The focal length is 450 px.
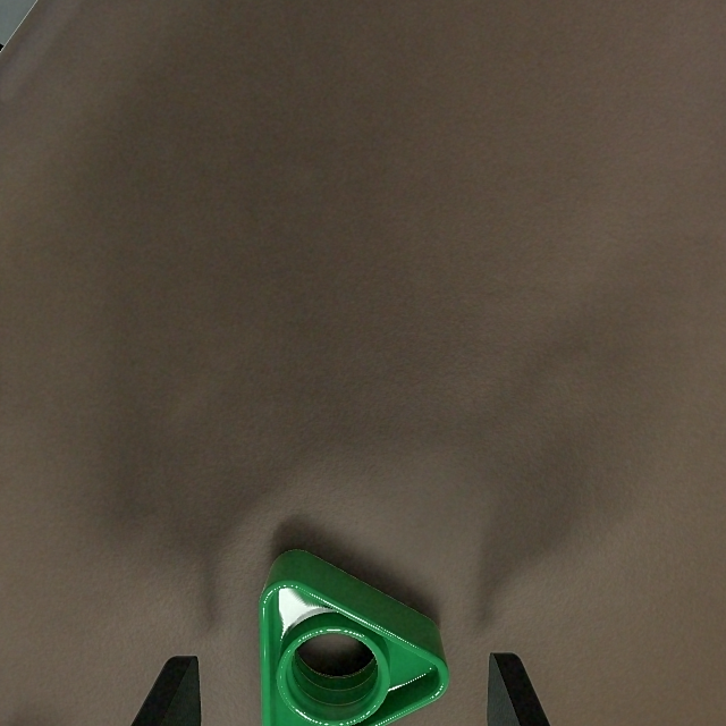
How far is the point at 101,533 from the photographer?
0.391ft

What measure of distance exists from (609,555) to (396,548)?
5.7 centimetres

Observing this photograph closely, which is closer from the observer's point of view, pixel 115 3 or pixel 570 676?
pixel 115 3

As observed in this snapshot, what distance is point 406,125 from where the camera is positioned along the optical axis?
106mm

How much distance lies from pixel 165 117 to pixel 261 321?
53 mm

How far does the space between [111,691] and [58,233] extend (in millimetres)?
125

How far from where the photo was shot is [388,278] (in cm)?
11.0

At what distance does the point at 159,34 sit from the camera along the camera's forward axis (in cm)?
10.4

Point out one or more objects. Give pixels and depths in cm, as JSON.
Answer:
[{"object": "green triangular nut", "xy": [402, 642], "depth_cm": 10.7}]

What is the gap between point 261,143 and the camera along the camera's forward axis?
0.107 metres

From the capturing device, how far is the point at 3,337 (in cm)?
11.3

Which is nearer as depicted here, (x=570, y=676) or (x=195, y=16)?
(x=195, y=16)

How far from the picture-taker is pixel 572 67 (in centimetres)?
10.4

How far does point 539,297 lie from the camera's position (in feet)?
0.363

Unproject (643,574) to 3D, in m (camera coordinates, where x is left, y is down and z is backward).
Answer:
(-0.075, 0.057, -0.119)

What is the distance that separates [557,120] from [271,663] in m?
0.147

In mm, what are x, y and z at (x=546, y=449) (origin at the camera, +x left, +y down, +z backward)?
(-47, 22, -116)
